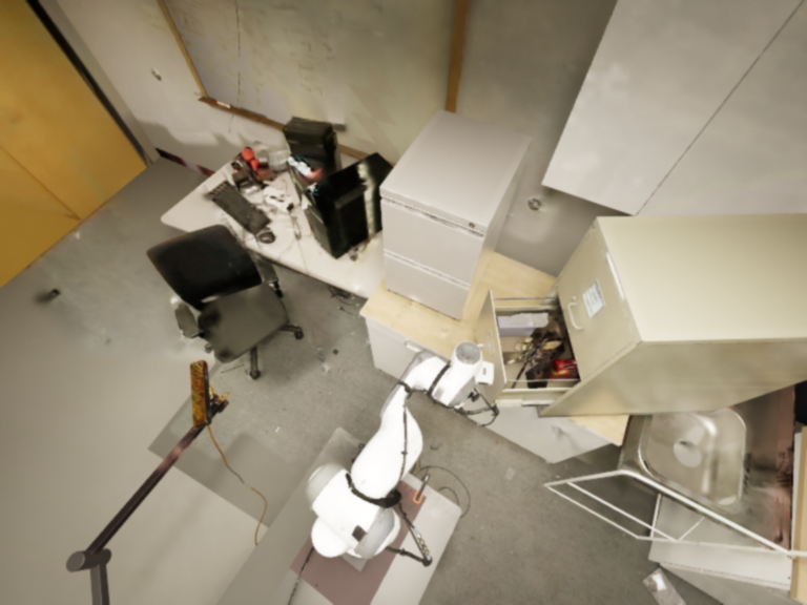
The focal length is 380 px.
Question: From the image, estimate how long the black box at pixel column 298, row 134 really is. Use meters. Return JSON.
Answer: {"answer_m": 0.26}

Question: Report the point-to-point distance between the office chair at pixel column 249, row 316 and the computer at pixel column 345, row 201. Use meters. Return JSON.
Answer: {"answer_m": 0.94}

